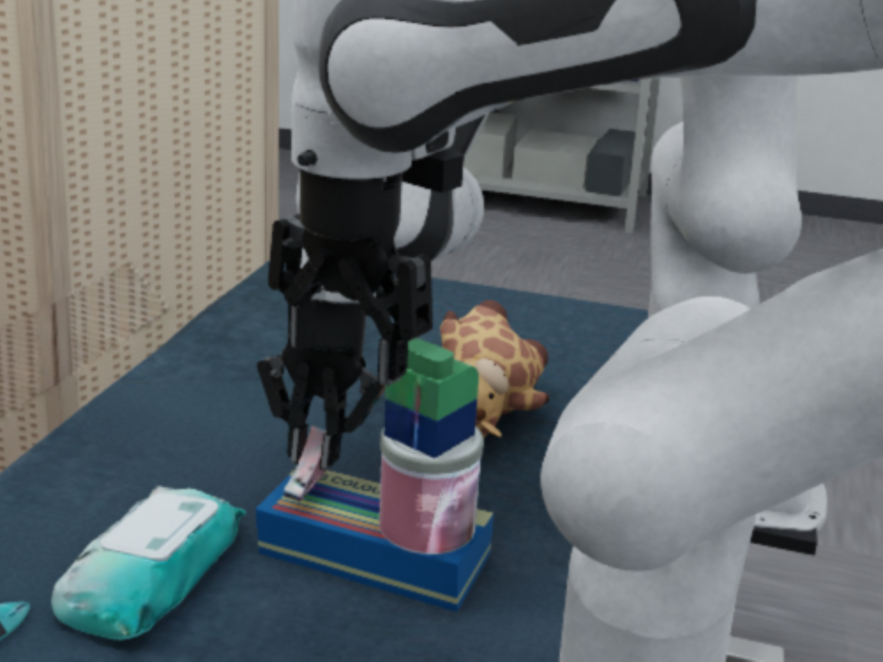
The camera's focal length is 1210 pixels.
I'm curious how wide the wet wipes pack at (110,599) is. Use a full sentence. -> A gripper closing on the wet wipes pack at (110,599) needs an opening of about 95 mm.
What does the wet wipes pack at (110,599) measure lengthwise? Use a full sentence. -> Tip to tip, the wet wipes pack at (110,599) measures about 179 mm.
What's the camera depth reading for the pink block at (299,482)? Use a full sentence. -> The pink block at (299,482) lies at roughly 1178 mm from the camera.
